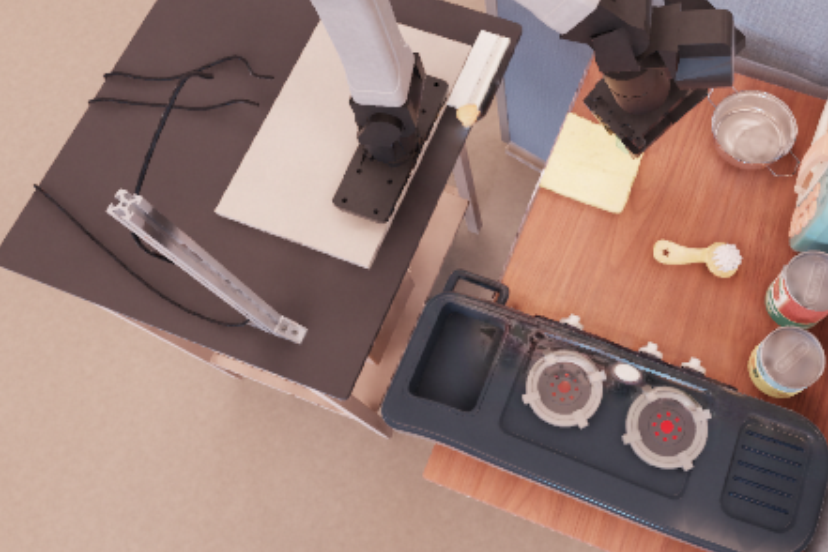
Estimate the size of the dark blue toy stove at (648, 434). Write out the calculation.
Physical span ≈ 44.8 cm
Edges: (409, 342), (824, 503)
Apparent span = √((824 − 409)² + (503 − 342)²) = 445 px
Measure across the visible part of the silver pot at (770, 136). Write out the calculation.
Physical span ≈ 9.5 cm
Edges: (713, 133), (795, 129)
Apparent span = √((795 − 713)² + (133 − 129)²) = 82 px
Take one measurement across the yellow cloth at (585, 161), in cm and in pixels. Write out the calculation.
Physical span ≈ 10.4 cm
Edges: (554, 149), (634, 181)
Apparent span = √((634 − 554)² + (181 − 149)²) = 86 px
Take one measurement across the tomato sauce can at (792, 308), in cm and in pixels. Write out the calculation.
Physical span ≈ 6.4 cm
Edges: (766, 291), (816, 323)
Apparent span = √((816 − 766)² + (323 − 291)²) = 59 px
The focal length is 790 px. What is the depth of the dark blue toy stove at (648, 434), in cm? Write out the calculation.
Distance from the camera = focal length × physical span / apparent span = 790 × 44.8 / 445 = 79.5 cm
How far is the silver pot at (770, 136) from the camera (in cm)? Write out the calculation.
Distance from the camera = focal length × physical span / apparent span = 790 × 9.5 / 82 = 91.5 cm
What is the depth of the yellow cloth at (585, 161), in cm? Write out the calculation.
Distance from the camera = focal length × physical span / apparent span = 790 × 10.4 / 86 = 95.5 cm
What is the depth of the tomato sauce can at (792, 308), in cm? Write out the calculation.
Distance from the camera = focal length × physical span / apparent span = 790 × 6.4 / 59 = 85.7 cm
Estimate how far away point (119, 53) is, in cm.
188.5
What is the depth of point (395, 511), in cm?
151.5
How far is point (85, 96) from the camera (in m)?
1.847
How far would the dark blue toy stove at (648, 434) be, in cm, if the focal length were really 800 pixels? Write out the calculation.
Distance from the camera = focal length × physical span / apparent span = 800 × 44.8 / 445 = 80.5 cm
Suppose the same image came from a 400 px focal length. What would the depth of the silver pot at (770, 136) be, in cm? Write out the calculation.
Distance from the camera = focal length × physical span / apparent span = 400 × 9.5 / 82 = 46.3 cm
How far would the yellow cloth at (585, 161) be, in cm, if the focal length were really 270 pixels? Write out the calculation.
Distance from the camera = focal length × physical span / apparent span = 270 × 10.4 / 86 = 32.7 cm
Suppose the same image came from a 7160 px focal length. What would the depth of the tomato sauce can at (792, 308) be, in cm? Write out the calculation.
Distance from the camera = focal length × physical span / apparent span = 7160 × 6.4 / 59 = 776.7 cm
